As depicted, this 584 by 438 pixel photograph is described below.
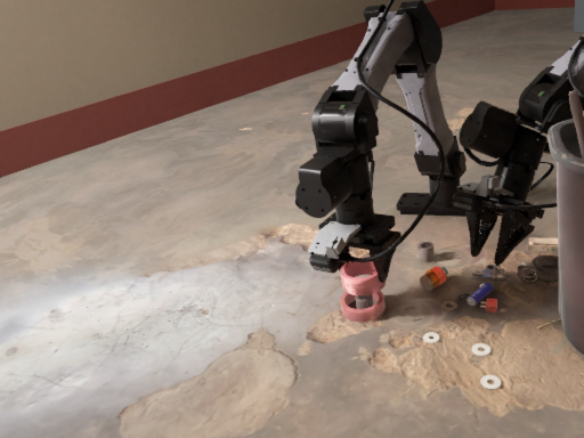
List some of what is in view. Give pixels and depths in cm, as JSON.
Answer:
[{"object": "blue battery", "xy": [479, 294], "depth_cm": 85.4}, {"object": "pink hollow cylinder", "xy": [349, 314], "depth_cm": 87.0}]

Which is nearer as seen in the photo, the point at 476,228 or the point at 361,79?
the point at 361,79

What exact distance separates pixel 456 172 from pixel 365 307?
0.374 m

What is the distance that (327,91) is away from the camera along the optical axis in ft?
2.535

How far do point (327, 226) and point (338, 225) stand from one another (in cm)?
1.6

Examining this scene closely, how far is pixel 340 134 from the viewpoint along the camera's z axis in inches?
29.13

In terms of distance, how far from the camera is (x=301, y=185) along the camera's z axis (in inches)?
28.60

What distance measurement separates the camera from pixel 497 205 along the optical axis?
30.40 inches

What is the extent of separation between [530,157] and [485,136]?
3.36 inches

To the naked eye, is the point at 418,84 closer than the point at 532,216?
No

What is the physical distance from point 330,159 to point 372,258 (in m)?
0.149

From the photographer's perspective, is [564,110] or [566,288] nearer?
[566,288]

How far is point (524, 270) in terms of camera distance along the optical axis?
0.887m

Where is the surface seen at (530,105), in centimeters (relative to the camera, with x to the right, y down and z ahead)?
(36.0, -17.1, 81.4)

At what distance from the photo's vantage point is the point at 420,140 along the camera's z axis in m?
1.037

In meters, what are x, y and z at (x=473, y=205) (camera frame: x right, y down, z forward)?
(0.264, -0.019, 0.785)

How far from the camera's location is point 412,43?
0.878 m

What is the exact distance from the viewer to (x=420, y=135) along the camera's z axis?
102.4 centimetres
